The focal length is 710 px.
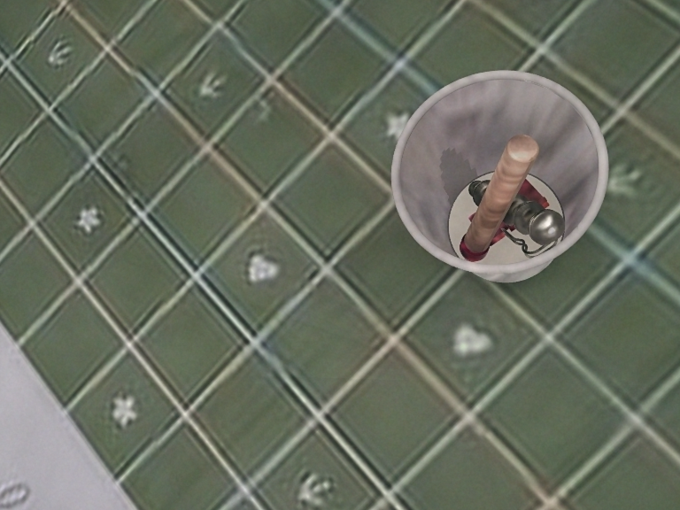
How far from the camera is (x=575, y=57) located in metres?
0.334

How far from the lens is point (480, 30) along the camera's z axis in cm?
35.0

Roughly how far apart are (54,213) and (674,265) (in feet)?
1.035

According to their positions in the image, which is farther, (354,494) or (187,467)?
(187,467)

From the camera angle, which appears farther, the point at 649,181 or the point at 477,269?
the point at 649,181

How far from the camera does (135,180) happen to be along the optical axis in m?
0.384

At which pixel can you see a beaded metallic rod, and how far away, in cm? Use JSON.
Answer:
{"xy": [540, 218], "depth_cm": 24.5}

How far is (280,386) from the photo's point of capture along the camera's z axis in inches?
13.35

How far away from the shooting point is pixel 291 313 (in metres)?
0.345

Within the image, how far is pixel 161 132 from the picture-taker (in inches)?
15.19

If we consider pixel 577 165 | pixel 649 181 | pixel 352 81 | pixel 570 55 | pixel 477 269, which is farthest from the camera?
pixel 352 81

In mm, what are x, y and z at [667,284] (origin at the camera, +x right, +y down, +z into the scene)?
(140, 13, 303)

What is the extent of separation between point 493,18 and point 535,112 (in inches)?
4.06

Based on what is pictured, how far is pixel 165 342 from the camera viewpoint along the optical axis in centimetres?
36.0

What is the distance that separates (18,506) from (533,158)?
30.8 cm

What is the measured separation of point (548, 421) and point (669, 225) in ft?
0.327

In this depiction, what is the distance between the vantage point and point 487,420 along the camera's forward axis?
1.021 ft

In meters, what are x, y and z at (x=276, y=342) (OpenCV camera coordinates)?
(-0.031, 0.042, 0.344)
